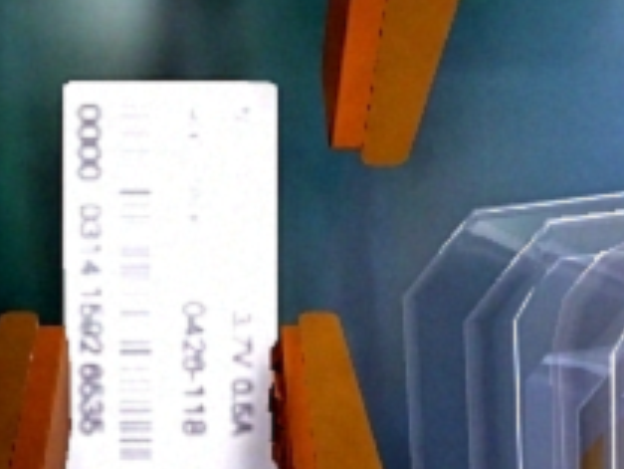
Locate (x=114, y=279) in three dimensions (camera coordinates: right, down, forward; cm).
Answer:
(-2.2, 0.5, 10.3)

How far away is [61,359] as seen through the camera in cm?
9.4

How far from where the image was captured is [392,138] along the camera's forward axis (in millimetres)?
87

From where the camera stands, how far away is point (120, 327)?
102 millimetres

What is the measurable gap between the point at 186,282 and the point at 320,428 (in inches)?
0.99

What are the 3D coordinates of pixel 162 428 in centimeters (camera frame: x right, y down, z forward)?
(-1.7, 2.2, 10.3)

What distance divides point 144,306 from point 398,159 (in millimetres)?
34

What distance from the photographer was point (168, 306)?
103 mm

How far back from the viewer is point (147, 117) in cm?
10.4

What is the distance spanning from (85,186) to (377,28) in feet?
0.13

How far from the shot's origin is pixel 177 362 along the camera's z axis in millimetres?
103

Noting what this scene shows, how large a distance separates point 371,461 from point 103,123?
0.05 meters

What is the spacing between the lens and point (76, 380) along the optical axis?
0.10 m

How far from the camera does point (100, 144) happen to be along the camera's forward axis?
10.3 centimetres
